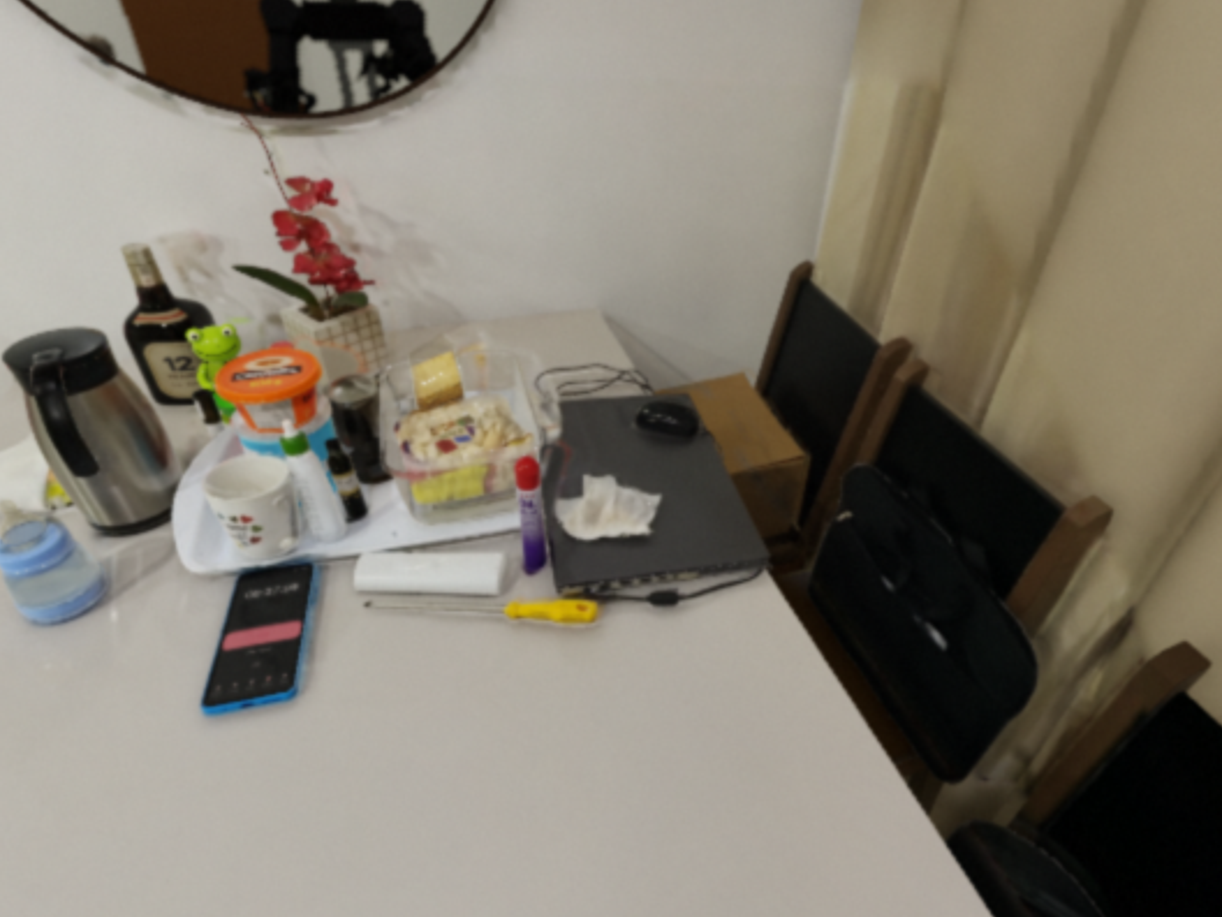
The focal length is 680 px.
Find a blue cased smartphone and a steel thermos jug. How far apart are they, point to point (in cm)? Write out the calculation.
Blue cased smartphone: at (267, 644), depth ≈ 66.8 cm
Steel thermos jug: at (116, 471), depth ≈ 74.7 cm
Offset across the image ≈ 27.0 cm
Depth offset = 74.7 - 66.8 = 7.9 cm
Distance = √(offset across the image² + depth offset²) = √(27.0² + 7.9²) = 28.1 cm
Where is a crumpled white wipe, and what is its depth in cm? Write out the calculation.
Position in the image: (609, 503)
Edges: (556, 507), (654, 507)
Size in the image = 654 - 556 = 98 px
Physical size ≈ 12.0 cm
Depth = focal length · physical size / size in the image = 680 · 12.0 / 98 = 83.3 cm
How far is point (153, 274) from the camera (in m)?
0.924
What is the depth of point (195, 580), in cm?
74.2
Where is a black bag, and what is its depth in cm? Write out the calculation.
Position in the image: (931, 649)
Edges: (840, 495), (1002, 728)
Size in the image = √((1002 - 840)² + (728 - 495)²) = 284 px
Physical size ≈ 38.4 cm
Depth = focal length · physical size / size in the image = 680 · 38.4 / 284 = 91.9 cm
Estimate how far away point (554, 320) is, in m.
1.299
